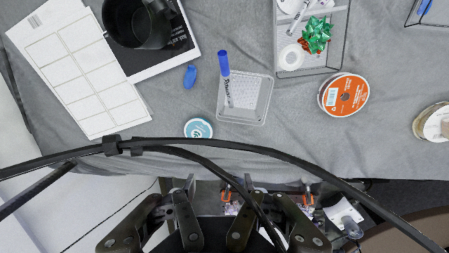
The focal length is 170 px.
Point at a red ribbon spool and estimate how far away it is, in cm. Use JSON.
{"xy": [329, 100], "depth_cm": 39.0}
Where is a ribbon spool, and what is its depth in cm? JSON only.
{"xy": [428, 127], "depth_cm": 40.3}
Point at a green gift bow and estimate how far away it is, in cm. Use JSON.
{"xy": [313, 22], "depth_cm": 32.7}
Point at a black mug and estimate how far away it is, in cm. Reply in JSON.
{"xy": [151, 31], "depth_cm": 27.3}
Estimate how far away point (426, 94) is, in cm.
39.5
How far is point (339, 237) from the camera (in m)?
0.587
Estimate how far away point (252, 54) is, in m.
0.383
